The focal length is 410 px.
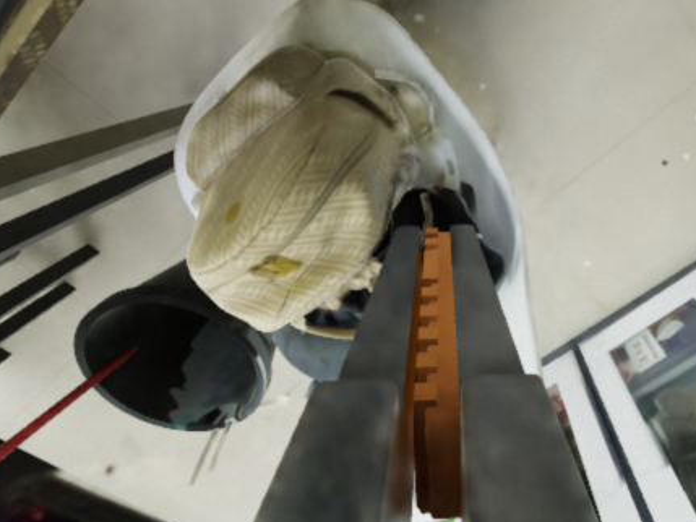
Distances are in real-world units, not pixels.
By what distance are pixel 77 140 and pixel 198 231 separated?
0.390m

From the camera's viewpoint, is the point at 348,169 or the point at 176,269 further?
the point at 176,269

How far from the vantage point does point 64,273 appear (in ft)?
4.328

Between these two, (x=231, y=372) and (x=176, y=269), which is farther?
(x=231, y=372)

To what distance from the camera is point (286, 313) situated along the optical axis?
0.463 metres

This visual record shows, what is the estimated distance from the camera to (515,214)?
52.3cm

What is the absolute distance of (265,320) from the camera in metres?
0.476

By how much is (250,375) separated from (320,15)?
0.925 m

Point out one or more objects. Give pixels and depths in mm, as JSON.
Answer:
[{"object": "beige backpack", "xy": [286, 216], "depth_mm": 395}, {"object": "black waste bin", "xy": [221, 354], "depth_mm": 1316}]

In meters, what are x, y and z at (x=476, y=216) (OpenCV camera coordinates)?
(0.207, -0.072, 0.613)

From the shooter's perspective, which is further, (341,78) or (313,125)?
(341,78)

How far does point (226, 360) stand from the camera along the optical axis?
129.7 cm

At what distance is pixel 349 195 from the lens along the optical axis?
0.402m

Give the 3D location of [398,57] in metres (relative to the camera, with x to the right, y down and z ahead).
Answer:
(0.072, -0.281, 0.539)

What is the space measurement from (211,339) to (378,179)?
105.4 centimetres

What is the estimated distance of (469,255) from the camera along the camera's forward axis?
2.24 inches

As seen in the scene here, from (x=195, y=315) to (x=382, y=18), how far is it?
1.067m

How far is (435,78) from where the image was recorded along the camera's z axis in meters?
0.536
